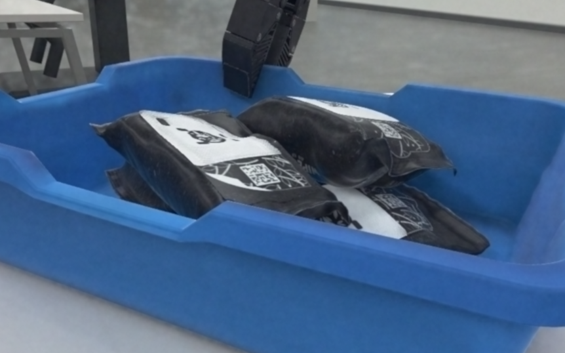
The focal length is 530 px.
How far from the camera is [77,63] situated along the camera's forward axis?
1.63 m

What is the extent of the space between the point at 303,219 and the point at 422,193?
172mm

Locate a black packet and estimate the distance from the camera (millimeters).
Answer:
(352,161), 266 millimeters

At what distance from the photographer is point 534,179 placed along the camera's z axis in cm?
31.9

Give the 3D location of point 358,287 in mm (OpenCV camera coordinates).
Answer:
(24, 34, 164)

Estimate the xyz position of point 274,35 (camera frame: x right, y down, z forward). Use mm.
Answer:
(-6, -110, 411)

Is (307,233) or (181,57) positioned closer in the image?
(307,233)

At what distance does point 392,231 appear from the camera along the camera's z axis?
0.27 m

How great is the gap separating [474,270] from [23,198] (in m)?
0.19

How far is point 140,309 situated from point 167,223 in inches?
3.01

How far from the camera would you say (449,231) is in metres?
0.29

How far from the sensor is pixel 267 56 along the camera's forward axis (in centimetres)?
41.5

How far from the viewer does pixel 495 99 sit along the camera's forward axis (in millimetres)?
331

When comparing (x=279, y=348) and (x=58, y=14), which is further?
(x=58, y=14)

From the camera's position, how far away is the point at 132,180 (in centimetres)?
31.7

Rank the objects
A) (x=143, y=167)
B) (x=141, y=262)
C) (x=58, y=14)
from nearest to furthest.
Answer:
(x=141, y=262), (x=143, y=167), (x=58, y=14)

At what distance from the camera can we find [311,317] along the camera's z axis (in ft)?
0.60
